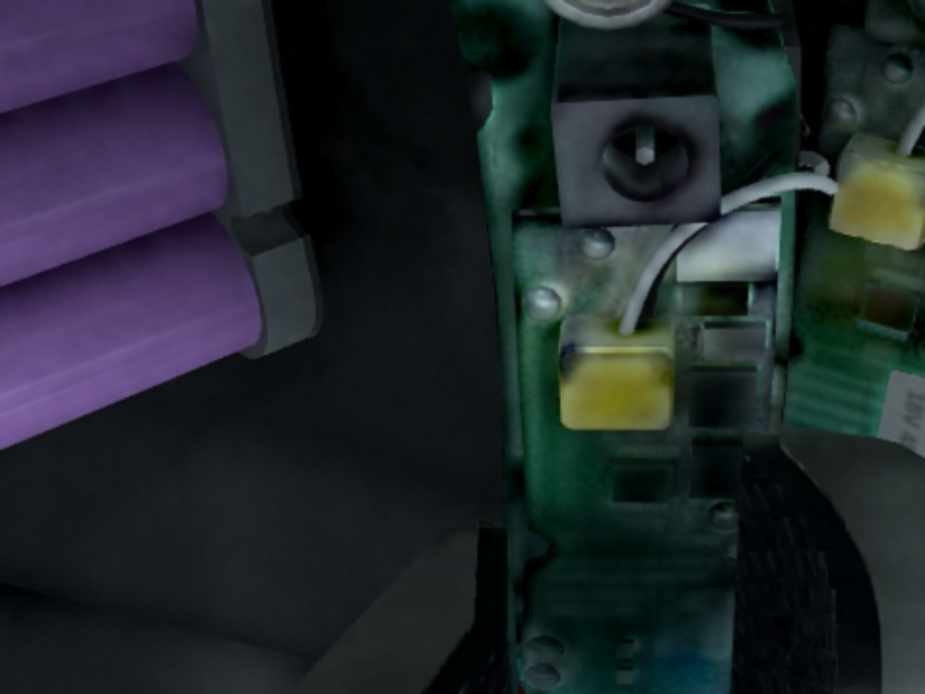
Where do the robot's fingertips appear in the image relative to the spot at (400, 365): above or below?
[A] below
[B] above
[A] below
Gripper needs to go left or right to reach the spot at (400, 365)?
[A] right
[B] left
[B] left
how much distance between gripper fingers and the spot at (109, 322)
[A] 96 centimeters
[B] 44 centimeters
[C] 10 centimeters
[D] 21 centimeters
[C] 10 centimeters
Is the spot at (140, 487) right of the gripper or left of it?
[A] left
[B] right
[A] left
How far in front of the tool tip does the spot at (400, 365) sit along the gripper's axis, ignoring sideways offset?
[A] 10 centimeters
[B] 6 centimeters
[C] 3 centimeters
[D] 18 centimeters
[A] 10 centimeters
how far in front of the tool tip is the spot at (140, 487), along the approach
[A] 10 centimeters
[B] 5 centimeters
[A] 10 centimeters
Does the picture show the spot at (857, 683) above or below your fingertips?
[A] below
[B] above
[A] below
